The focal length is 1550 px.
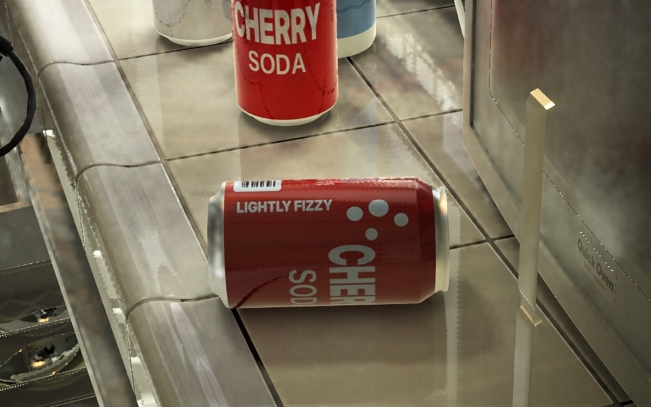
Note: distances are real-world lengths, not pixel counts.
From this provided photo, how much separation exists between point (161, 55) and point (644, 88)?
50.0 cm

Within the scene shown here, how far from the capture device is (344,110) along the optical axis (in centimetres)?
100.3

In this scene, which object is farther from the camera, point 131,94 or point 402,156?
point 131,94

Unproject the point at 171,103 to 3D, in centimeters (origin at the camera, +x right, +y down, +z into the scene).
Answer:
(-10.1, -6.5, 101.7)

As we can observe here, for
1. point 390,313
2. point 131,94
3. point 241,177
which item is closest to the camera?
point 390,313

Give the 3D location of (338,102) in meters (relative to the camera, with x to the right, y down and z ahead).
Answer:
(0.009, -0.066, 1.014)

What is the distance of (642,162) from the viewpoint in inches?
26.19

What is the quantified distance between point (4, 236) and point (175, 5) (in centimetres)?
26.3

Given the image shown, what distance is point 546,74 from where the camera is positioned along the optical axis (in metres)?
0.76

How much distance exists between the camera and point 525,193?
271mm

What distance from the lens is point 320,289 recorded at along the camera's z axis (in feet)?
2.57

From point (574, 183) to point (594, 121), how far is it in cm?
4.6

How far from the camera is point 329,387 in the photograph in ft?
2.48

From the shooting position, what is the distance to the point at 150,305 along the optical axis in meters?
0.81

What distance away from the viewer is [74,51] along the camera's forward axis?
3.560ft

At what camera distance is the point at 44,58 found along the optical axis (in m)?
1.07

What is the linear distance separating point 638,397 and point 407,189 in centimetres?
16.1

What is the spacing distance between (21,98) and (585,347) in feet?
2.31

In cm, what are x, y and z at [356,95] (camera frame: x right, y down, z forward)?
(2.1, -7.1, 102.2)

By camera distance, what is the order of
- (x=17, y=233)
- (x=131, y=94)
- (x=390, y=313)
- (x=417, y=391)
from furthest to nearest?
(x=17, y=233), (x=131, y=94), (x=390, y=313), (x=417, y=391)

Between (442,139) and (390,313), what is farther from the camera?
(442,139)

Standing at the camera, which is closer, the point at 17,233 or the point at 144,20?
the point at 144,20

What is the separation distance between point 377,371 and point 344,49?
0.35m
